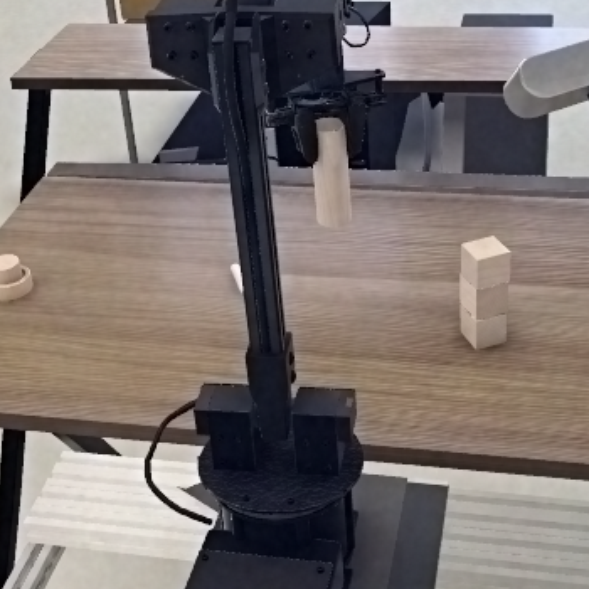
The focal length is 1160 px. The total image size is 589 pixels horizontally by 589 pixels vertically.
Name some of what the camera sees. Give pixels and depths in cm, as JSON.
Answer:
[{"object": "long cylinder", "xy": [337, 196], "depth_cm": 97.4}, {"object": "wooden cube", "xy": [488, 270], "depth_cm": 94.5}]

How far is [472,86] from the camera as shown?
1131 millimetres

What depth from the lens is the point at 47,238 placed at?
119.6cm

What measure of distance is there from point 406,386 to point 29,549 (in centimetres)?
31.7

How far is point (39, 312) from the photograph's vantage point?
108.0 centimetres

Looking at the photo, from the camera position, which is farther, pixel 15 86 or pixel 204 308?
pixel 15 86

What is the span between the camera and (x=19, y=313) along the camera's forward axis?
3.544 feet

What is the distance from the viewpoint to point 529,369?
95.9 cm

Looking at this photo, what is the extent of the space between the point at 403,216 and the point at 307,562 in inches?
20.49

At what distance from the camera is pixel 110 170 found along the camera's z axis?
1.309 metres

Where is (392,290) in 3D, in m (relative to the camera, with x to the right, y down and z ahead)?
(0.090, -0.004, 1.071)

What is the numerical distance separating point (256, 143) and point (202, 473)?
0.240m

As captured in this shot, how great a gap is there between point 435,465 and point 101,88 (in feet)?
1.827

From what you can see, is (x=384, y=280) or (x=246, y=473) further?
(x=384, y=280)

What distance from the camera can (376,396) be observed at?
94.3 centimetres

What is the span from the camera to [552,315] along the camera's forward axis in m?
1.020

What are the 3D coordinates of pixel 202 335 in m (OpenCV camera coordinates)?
(-0.081, 0.036, 1.031)
